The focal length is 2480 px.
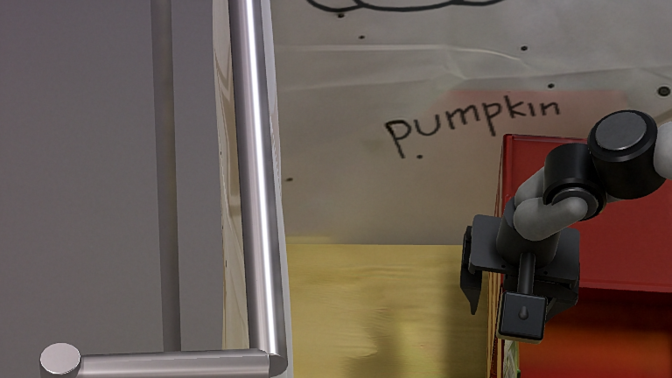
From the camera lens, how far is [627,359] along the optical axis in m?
2.524

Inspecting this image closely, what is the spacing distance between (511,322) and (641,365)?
0.306 meters

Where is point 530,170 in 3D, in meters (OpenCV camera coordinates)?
(0.205, -0.020, 2.611)

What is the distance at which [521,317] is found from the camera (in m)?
2.260

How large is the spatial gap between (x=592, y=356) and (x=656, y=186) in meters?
0.351

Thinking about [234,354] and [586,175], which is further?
[586,175]

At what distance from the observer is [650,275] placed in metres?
2.513

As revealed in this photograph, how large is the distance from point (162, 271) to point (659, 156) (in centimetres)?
90.5

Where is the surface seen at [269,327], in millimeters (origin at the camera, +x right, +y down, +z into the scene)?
(-36, 74, 1322)

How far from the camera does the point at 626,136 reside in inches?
86.56

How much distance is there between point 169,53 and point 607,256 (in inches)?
20.78

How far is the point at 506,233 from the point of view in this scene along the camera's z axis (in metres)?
2.296

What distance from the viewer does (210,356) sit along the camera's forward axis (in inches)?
51.49

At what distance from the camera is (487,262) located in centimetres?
231.3

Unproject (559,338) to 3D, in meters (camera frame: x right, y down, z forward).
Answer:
(0.229, 0.153, 2.540)

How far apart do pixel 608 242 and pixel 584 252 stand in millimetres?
29

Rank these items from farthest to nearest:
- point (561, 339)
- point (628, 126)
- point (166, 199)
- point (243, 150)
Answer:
point (166, 199) → point (561, 339) → point (628, 126) → point (243, 150)

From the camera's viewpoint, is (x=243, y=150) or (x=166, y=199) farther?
(x=166, y=199)

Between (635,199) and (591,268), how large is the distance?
0.110 m

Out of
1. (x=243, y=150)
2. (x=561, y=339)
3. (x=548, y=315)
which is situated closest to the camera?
(x=243, y=150)

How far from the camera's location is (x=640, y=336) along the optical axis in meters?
2.545

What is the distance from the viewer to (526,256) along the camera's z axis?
2.291 meters
